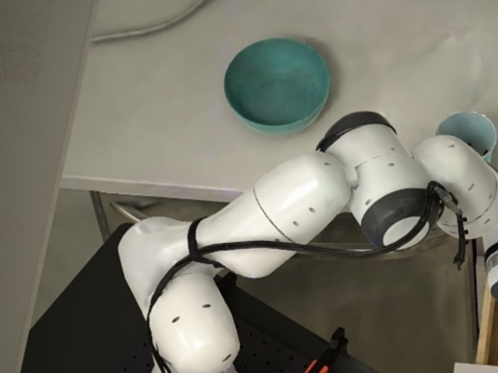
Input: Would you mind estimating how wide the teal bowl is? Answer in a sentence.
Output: That'd be about 0.17 metres.
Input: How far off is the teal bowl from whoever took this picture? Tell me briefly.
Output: Estimated at 4.56 metres.
